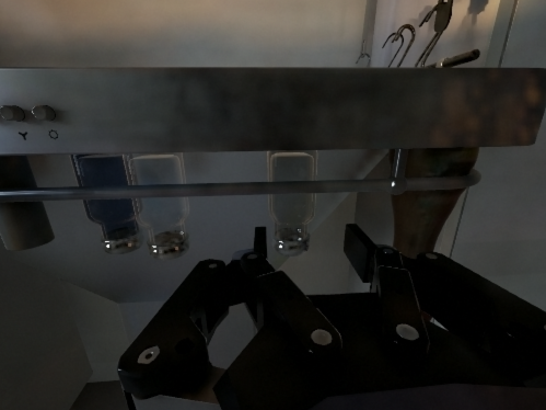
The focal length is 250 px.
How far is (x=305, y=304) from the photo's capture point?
8.1 centimetres

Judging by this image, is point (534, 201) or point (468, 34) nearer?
point (468, 34)

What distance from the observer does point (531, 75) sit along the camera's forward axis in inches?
6.27

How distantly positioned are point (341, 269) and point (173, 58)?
2.361 feet

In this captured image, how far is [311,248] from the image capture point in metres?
0.742

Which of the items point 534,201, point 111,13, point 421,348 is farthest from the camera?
point 111,13

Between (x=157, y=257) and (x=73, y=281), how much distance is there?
311 mm

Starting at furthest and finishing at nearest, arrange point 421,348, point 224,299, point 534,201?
point 534,201 → point 224,299 → point 421,348

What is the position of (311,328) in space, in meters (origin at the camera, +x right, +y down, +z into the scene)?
(0.011, 0.037, 0.072)

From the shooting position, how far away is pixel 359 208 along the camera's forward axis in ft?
2.233

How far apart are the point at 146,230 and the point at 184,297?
27.6 centimetres

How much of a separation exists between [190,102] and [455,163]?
21.2 cm

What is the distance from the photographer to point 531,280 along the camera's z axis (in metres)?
0.405

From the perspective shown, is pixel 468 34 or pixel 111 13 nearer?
pixel 468 34

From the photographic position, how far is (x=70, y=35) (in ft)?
1.801

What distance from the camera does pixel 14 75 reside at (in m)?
0.145

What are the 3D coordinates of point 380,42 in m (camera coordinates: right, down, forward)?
(0.234, -0.353, 0.552)

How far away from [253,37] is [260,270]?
61.2 cm

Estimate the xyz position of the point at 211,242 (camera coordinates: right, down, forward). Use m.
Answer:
(-0.090, 0.057, 0.359)

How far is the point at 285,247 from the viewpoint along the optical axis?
0.220m

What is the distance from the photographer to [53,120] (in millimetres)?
152

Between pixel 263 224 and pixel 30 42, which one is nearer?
pixel 263 224

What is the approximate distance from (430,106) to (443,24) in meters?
0.203
